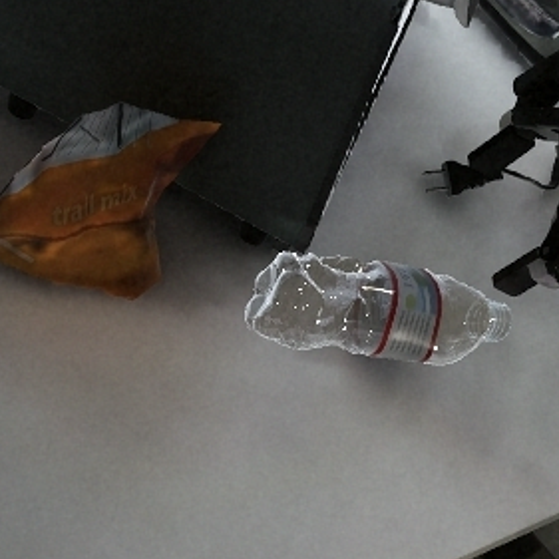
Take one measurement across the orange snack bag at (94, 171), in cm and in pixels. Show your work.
Actual size ~ 10.9 cm
Edges: (53, 282), (122, 101)
Size in the image = sqrt((122 - 53)**2 + (282 - 101)**2) = 194 px
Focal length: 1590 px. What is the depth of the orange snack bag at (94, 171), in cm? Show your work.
Distance = focal length * actual size / size in the image = 1590 * 10.9 / 194 = 89.3 cm
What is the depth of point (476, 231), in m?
1.132
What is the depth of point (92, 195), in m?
0.876
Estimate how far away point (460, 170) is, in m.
1.129
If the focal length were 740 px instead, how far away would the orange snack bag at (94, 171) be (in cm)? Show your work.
Distance = focal length * actual size / size in the image = 740 * 10.9 / 194 = 41.6 cm
